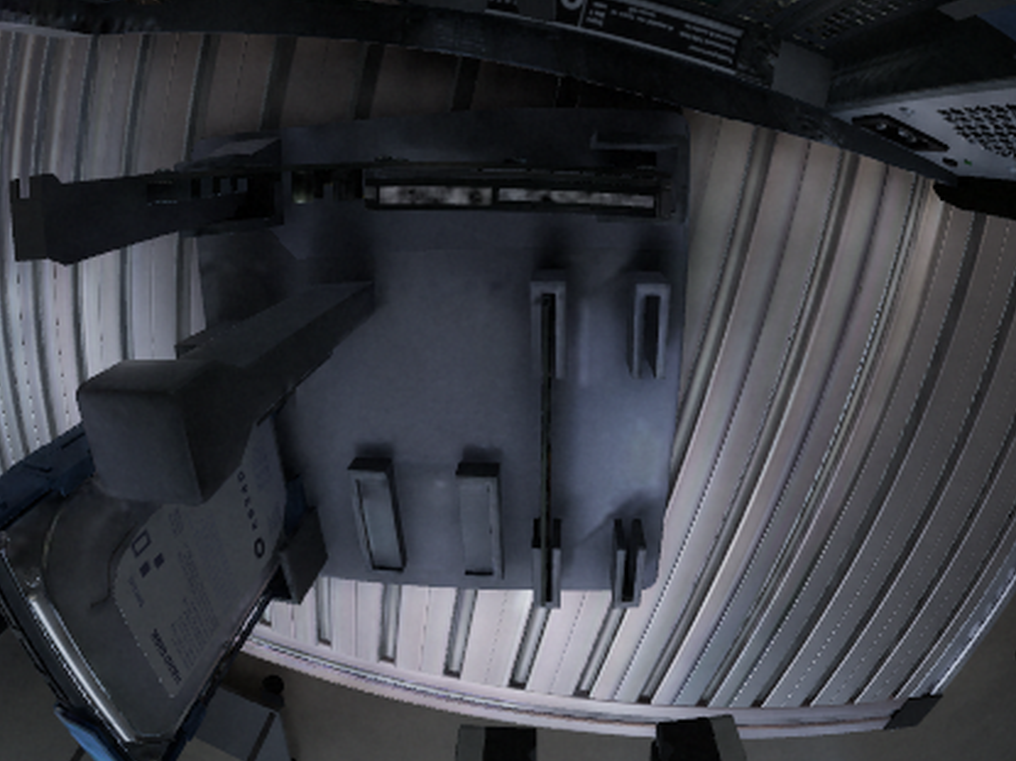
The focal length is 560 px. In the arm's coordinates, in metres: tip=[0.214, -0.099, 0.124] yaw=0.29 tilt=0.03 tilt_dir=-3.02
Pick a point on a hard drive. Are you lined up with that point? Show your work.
Hard drive: pixel (133, 649)
Going straight down, the gripper lands at: (580, 427)
Gap right in the image ≈ -0.130 m
Gap up in the image ≈ -0.017 m
Image right, in the arm's axes = (cos(yaw), sin(yaw)) = (cos(0.29), sin(0.29)) = (0.958, 0.286)
Image up, in the arm's axes = (-sin(yaw), cos(yaw)) = (-0.286, 0.958)
Move = gap right × image right + gap up × image up = -0.130 × (0.958, 0.286) + (-0.017) × (-0.286, 0.958) = (-0.120, -0.053) m
Target = tip + move = (0.214, -0.099) + (-0.120, -0.053) = (0.094, -0.152) m
Distance to move = √((-0.120)² + (-0.053)²) = 0.131 m
Lined up (within 0.02 m)? 0.131 ≥ 0.02, so no
